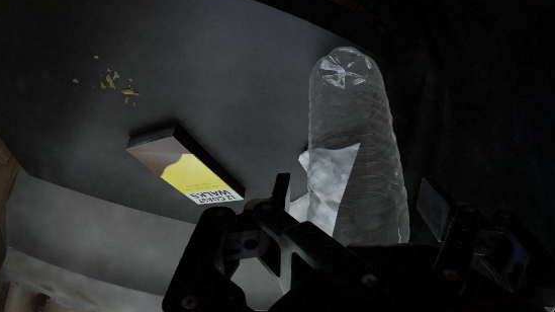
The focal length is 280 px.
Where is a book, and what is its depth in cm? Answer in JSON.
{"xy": [169, 146], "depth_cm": 30.8}
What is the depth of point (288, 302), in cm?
7.3
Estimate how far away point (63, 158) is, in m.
0.384
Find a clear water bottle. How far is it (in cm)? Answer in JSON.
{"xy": [359, 124], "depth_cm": 16.1}
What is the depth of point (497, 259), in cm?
11.2
